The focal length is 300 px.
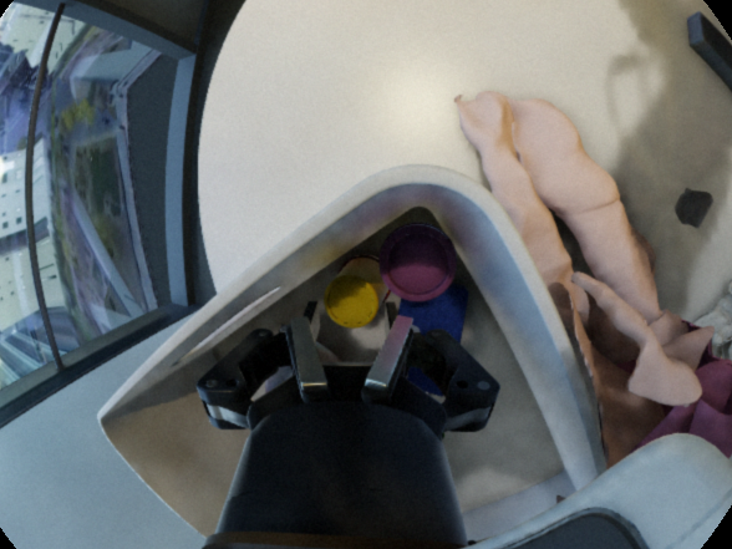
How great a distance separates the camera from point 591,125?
183 mm

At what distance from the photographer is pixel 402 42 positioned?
19.6 cm

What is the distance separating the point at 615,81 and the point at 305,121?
0.931ft

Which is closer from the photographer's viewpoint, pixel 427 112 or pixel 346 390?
pixel 346 390

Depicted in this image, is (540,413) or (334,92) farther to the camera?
(540,413)

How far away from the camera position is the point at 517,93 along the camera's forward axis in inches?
7.51

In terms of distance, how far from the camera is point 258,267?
0.284ft

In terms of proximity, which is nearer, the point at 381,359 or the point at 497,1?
the point at 381,359

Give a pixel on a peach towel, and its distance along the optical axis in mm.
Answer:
(525, 152), 191 mm

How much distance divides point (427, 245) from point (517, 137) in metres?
0.117

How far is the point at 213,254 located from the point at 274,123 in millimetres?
138

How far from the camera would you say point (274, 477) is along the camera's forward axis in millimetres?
60

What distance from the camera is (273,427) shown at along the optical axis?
80 millimetres

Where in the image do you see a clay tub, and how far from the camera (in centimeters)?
(345, 298), 19.2 centimeters

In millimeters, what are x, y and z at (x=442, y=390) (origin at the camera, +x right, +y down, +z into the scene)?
(42, 63, 153)

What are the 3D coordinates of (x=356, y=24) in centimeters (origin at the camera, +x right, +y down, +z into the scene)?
(-0.6, -21.3, 19.6)

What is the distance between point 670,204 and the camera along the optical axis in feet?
0.589

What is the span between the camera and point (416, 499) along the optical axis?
5.7 centimetres

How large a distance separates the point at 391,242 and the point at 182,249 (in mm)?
1650
